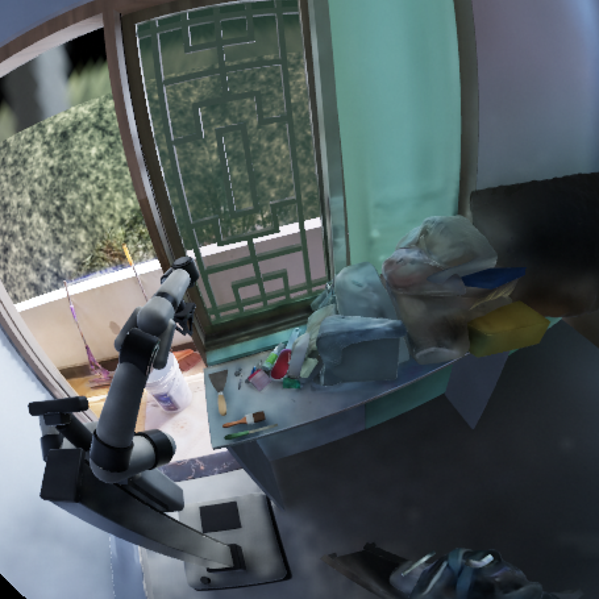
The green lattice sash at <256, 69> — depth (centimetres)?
About 71.0 centimetres.
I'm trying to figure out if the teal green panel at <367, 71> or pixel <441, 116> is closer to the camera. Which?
The teal green panel at <367, 71>.
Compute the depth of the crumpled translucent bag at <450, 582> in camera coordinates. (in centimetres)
About 55.9 centimetres.
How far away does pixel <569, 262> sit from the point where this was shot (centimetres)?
About 92.2 centimetres.
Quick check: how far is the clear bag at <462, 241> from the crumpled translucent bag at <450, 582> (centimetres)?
About 112.1 centimetres.
